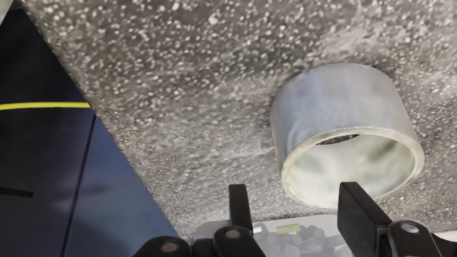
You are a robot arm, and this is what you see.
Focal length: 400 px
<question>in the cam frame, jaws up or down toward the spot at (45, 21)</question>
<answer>Up</answer>
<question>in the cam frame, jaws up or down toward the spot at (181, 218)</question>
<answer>Down</answer>
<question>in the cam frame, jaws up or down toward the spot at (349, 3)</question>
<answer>Up</answer>
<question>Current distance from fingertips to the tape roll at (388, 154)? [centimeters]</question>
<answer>11.8 centimetres</answer>
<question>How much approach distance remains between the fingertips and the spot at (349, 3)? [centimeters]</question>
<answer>5.7 centimetres</answer>
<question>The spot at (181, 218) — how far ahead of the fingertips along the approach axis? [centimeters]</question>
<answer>19.0 centimetres</answer>
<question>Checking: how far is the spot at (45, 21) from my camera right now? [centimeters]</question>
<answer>20.5 centimetres</answer>
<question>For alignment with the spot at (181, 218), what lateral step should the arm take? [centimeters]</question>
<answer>Left by 6.3 centimetres</answer>
